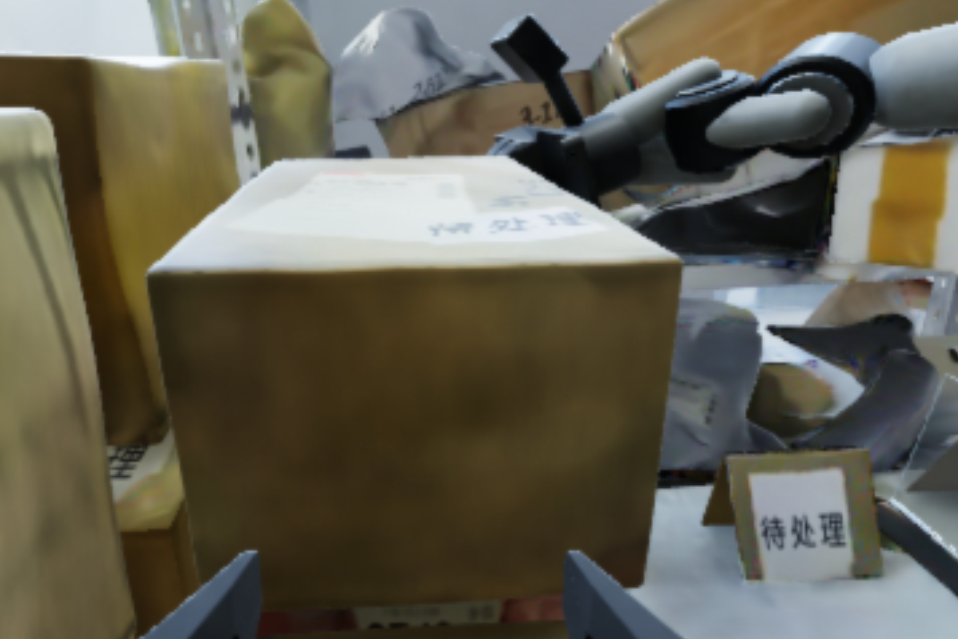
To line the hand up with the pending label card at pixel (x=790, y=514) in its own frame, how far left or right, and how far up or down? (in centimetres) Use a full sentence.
In the gripper's frame, pointing the fingers straight at the pending label card at pixel (x=790, y=514) calls for a shift of 28.8 cm right and 18.9 cm down.
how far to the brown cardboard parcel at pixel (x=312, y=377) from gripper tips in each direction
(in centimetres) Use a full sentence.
Relative to the gripper's fingertips, the brown cardboard parcel at pixel (x=312, y=377) is positioned 2.6 cm left, 3.0 cm up and 3.2 cm forward.
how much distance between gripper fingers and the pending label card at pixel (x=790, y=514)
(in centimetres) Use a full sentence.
The Euclidean distance from the gripper fingertips to the pending label card at pixel (x=790, y=514) is 42.9 cm.
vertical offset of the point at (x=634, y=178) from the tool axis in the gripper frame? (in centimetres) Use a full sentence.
The up/down move of the end effector in its own frame that lines it up with the point at (x=634, y=178) is 6.3 cm up.
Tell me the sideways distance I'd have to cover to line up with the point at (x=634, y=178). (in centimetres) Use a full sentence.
In the left-right direction, the point at (x=634, y=178) is displaced from the claw by 15.8 cm right.
